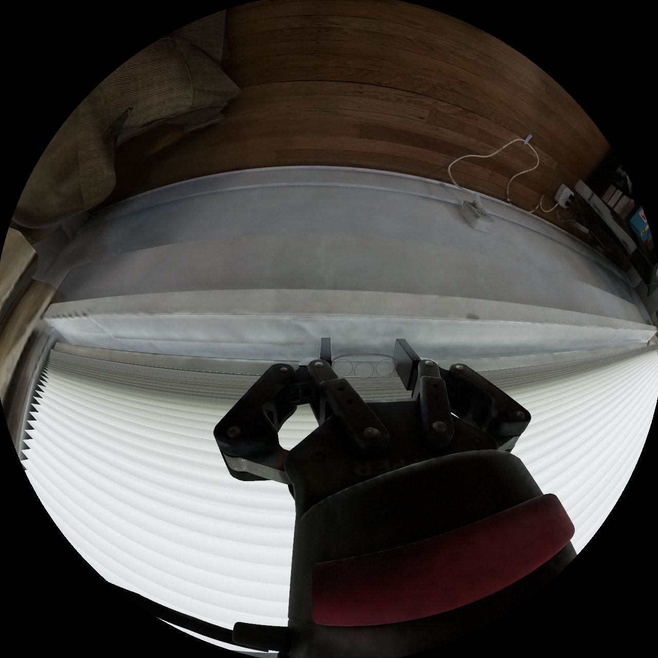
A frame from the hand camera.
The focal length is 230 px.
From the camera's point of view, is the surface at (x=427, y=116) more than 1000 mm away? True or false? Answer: False.
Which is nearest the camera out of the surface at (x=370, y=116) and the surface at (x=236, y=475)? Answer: The surface at (x=236, y=475) sits closer.
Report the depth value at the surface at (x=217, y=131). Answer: Somewhere near 537 mm.
